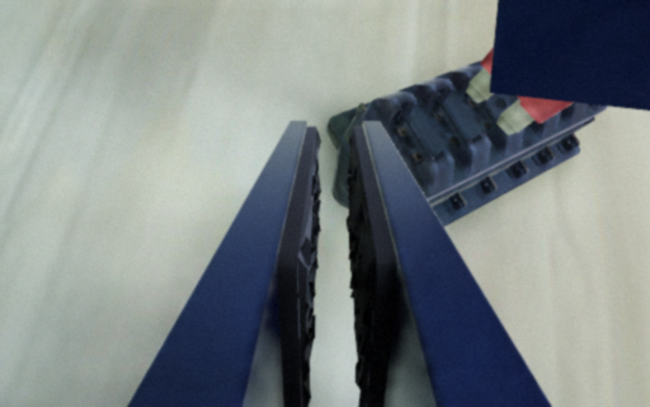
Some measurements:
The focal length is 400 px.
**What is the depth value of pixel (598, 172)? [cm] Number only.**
16.9

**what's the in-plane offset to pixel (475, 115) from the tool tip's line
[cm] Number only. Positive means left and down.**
[-4.5, -0.4]

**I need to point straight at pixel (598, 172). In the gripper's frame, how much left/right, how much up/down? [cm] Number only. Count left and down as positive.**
[-11.3, 2.8]

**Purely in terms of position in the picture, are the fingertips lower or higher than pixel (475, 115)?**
lower

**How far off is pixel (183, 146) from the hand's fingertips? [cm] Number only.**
6.5

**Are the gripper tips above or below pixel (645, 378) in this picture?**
above

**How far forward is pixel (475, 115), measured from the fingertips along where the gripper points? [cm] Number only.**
4.5

